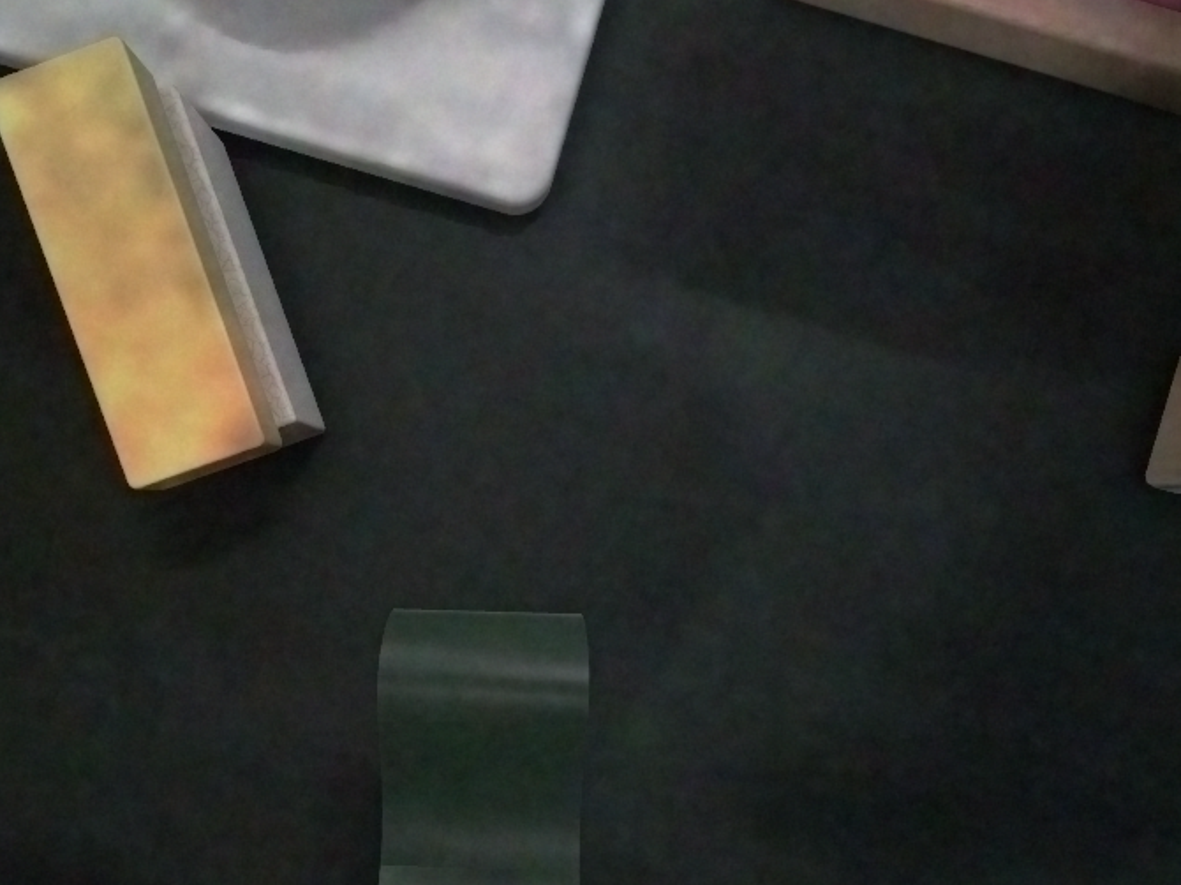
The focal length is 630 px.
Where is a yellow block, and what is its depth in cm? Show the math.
Pixel: (189, 339)
Opposite edges: (78, 49), (231, 466)
Apparent size = sqrt((231 - 78)^2 + (466 - 49)^2) = 444 px
Real size: about 7.8 cm
Distance = focal length * real size / apparent size = 630 * 7.8 / 444 = 11.1 cm
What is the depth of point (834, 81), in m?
0.14
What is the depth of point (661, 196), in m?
0.14
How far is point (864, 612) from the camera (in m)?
0.15
